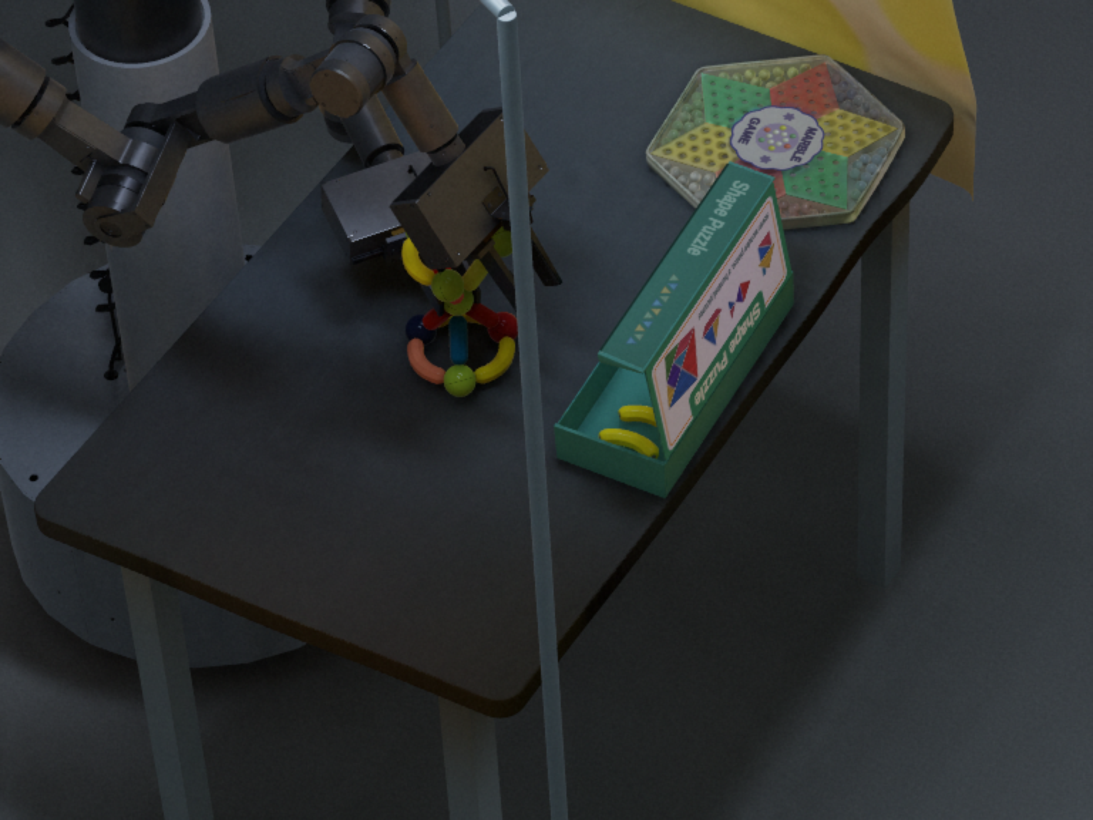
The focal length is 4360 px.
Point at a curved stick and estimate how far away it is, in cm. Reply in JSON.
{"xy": [484, 376], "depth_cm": 460.4}
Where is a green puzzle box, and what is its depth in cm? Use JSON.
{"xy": [725, 286], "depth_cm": 450.4}
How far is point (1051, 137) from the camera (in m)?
5.916
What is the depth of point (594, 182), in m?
4.828
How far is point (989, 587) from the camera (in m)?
5.374
